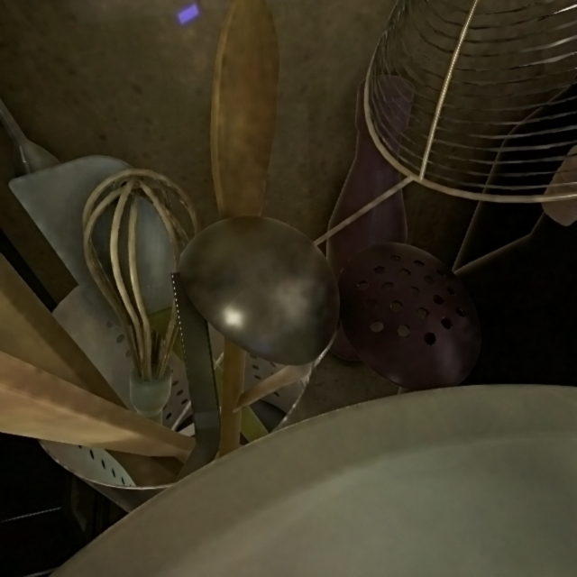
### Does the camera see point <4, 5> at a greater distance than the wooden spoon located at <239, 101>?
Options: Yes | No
Yes

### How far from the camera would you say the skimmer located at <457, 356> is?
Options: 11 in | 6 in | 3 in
6 in

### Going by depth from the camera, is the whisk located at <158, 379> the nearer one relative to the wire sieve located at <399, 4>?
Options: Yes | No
No

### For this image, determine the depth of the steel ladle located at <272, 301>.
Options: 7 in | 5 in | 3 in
5 in

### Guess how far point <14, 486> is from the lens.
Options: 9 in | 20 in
9 in

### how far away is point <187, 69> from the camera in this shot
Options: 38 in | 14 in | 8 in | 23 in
8 in

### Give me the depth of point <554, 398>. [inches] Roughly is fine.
3 in.

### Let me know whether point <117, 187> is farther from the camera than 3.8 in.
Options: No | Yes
Yes

